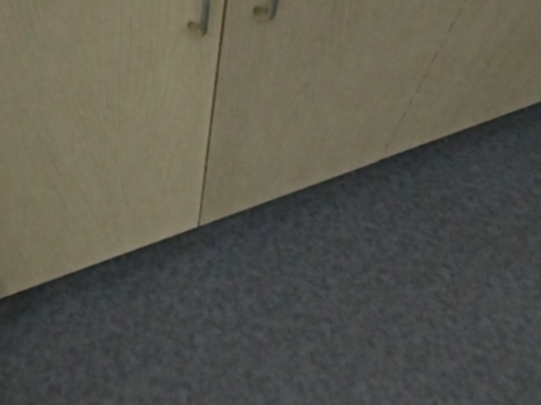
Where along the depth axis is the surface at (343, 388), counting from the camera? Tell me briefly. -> The surface at (343, 388) is at a depth of 803 mm.
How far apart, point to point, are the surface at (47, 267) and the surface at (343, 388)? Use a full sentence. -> A straight line from the surface at (47, 267) to the surface at (343, 388) would be 494 mm long.
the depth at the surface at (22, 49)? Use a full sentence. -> The estimated depth of the surface at (22, 49) from the camera is 366 mm.
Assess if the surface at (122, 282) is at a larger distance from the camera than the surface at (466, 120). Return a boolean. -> false
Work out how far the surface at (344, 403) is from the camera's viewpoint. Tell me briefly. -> The surface at (344, 403) is at a depth of 790 mm.
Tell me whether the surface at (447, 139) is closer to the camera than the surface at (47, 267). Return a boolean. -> false
